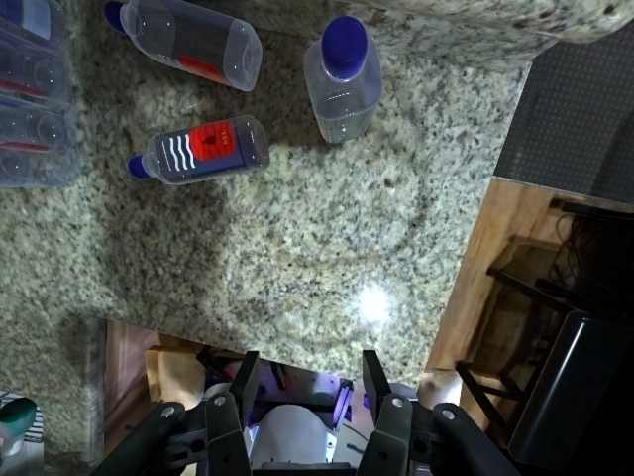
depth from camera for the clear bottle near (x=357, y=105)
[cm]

Approx. 20.2 cm.

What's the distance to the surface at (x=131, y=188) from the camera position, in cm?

Approx. 37.7 cm.

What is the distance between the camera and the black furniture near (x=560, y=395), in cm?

Approx. 80.7 cm.

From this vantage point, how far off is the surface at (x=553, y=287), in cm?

Approx. 115.2 cm.

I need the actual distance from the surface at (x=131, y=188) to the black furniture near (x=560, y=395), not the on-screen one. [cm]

Approx. 129.3 cm.

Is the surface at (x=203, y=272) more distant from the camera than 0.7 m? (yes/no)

No.

